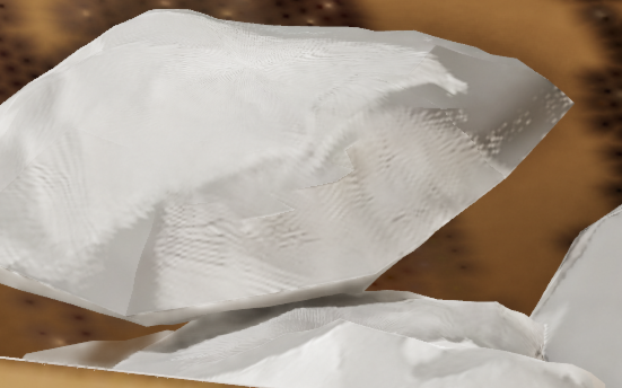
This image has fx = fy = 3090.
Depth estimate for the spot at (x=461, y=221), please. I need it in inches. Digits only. 21.3
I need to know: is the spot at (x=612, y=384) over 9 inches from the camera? yes
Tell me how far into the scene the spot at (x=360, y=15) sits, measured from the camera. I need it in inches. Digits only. 19.6
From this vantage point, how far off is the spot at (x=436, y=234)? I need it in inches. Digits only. 21.4
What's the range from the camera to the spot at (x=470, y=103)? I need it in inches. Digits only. 19.0
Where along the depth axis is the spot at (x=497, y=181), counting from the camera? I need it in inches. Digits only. 19.2
